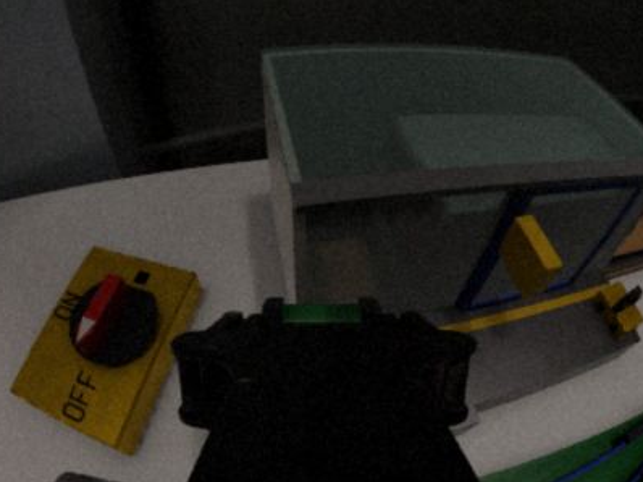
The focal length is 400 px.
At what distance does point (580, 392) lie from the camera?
0.265 m

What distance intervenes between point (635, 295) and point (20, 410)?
496mm

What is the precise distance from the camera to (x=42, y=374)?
0.231 meters

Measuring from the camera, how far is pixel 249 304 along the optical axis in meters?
0.314

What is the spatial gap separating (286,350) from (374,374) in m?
0.027

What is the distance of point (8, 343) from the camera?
0.273 meters

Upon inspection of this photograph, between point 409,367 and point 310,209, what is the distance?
0.275ft

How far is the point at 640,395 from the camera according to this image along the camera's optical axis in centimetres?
25.7

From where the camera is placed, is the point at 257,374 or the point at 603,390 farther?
the point at 603,390

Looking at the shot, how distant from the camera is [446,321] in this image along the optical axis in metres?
0.268

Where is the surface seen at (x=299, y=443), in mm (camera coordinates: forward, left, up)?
(60, 4, -33)

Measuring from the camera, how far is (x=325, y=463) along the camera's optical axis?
55 millimetres

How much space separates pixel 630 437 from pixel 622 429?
0.093 feet

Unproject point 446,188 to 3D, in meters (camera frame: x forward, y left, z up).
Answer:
(0.166, -0.054, 0.023)

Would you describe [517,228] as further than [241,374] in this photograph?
Yes

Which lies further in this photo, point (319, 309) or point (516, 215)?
point (516, 215)

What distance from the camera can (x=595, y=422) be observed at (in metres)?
0.246
